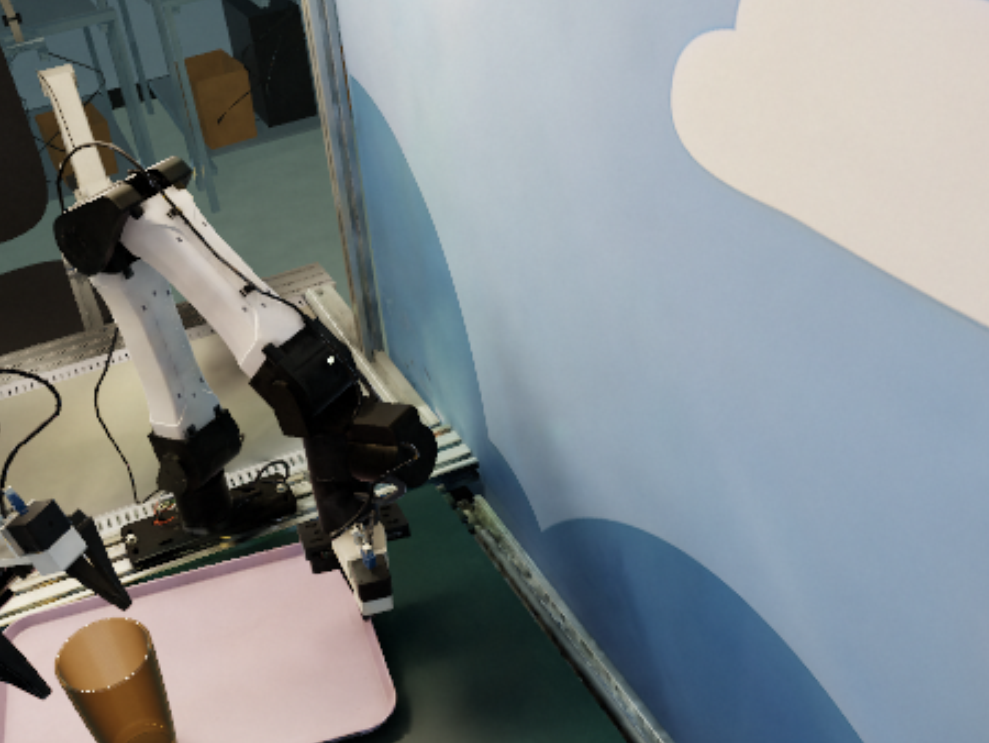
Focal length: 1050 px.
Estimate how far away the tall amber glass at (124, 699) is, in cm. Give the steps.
True span ≈ 7.3 cm
Endpoints: (79, 715), (164, 686)
Span in the image = √((164 − 79)² + (715 − 686)²) = 90 px
Distance = focal length × true span / span in the image = 1050 × 7.3 / 90 = 85.2 cm
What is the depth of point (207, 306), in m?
0.951
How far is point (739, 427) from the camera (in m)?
0.693
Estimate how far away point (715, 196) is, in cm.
63.6
